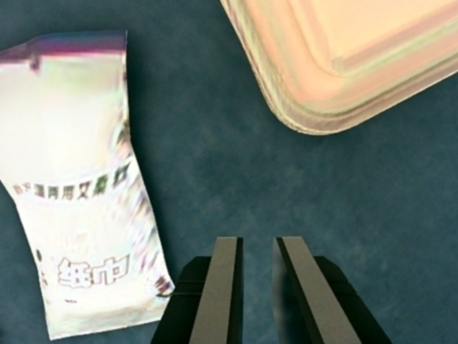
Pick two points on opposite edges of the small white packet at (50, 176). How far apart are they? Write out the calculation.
Actual span ≈ 21.7 cm
Edges: (26, 42), (80, 334)
Apparent span = √((80 - 26)² + (334 - 42)²) = 297 px
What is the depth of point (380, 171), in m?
0.23
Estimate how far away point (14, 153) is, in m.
0.17
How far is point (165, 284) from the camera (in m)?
0.22
